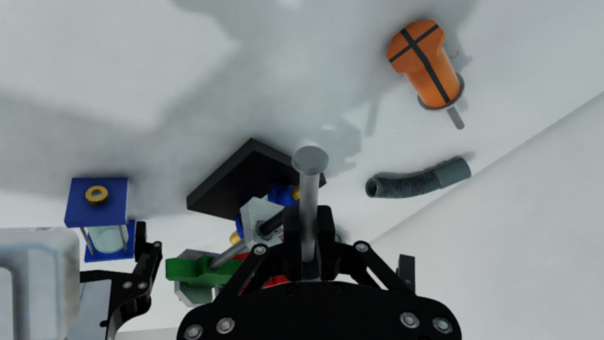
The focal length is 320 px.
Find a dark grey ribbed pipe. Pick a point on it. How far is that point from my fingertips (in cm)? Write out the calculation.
Where the fingertips would meet: at (306, 218), depth ~ 16.6 cm
Dark grey ribbed pipe: at (434, 179), depth ~ 42.0 cm
Ahead = object depth - fingertip depth = 42.0 - 16.6 = 25.4 cm
Right of the fingertips ~ 17.7 cm
Down from the fingertips ~ -2.2 cm
Distance = sqrt(ahead**2 + right**2 + down**2) = sqrt(25.4**2 + 17.7**2 + (-2.2)**2) = 31.0 cm
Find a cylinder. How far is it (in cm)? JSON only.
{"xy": [92, 211], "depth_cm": 28.4}
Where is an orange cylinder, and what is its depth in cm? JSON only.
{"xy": [427, 72], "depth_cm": 24.1}
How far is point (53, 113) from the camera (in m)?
0.240
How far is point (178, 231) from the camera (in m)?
0.419
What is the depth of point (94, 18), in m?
0.194
